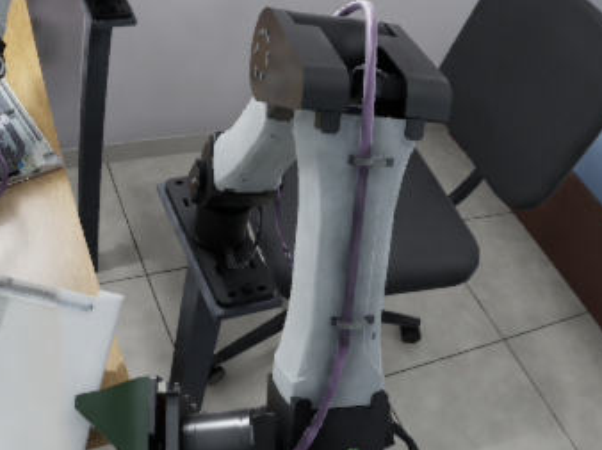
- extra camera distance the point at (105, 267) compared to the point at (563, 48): 0.52 metres
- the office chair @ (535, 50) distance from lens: 1.20 metres
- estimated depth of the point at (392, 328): 1.74 metres
